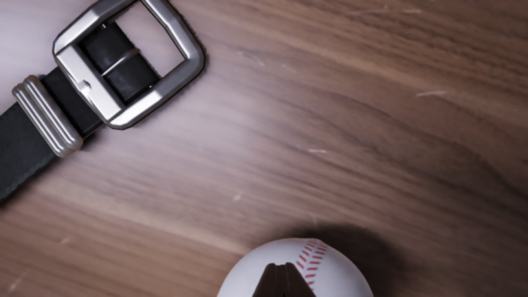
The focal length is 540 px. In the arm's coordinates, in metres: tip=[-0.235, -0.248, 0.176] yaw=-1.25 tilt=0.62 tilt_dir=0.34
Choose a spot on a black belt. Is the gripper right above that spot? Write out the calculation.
Black belt: at (72, 95)
Spot straight below the gripper: (274, 159)
Gap right in the image ≈ -0.094 m
Gap up in the image ≈ 0.031 m
Image right, in the arm's axes = (cos(yaw), sin(yaw)) = (cos(-1.25), sin(-1.25)) = (0.315, -0.949)
Image up, in the arm's axes = (-sin(yaw), cos(yaw)) = (0.949, 0.315)
Move = gap right * image right + gap up * image up = -0.094 * (0.315, -0.949) + 0.031 * (0.949, 0.315) = (0.000, 0.099) m
New position = tip + move = (-0.235, -0.248) + (0.000, 0.099) = (-0.235, -0.149) m
Length of the move = sqrt(0.000^2 + 0.099^2) = 0.099 m
Lined up (within 0.02 m)? 0.099 >= 0.02, so no
